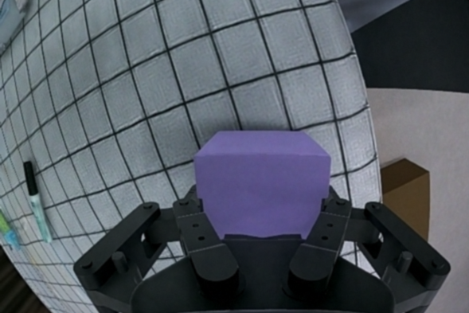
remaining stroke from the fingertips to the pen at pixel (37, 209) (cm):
1.9
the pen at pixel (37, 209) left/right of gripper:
left
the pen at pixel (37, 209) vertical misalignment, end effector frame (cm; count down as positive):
+5.5
